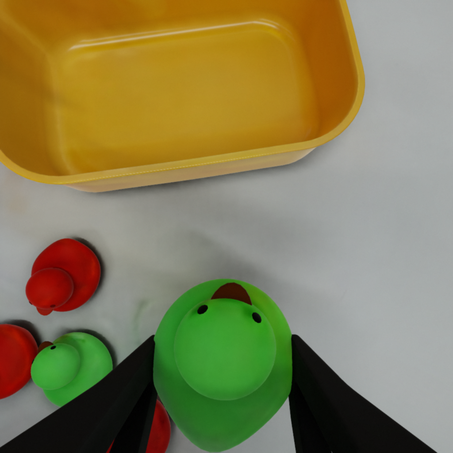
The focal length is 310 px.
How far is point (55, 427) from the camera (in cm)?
6.0
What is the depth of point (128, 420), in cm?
9.3
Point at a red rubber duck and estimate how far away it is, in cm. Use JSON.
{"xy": [54, 286], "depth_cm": 20.0}
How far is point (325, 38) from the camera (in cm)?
23.5
